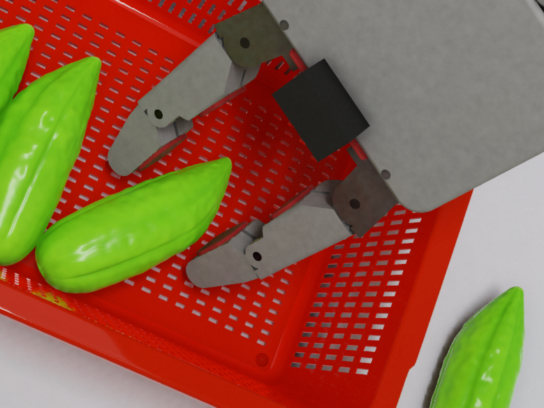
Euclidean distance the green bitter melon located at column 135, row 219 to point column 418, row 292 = 6.6 inches
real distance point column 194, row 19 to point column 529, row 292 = 12.3 inches
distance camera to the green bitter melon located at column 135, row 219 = 21.1 inches
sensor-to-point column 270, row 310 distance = 24.0 inches
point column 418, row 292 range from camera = 20.8 inches
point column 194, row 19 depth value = 23.9 inches
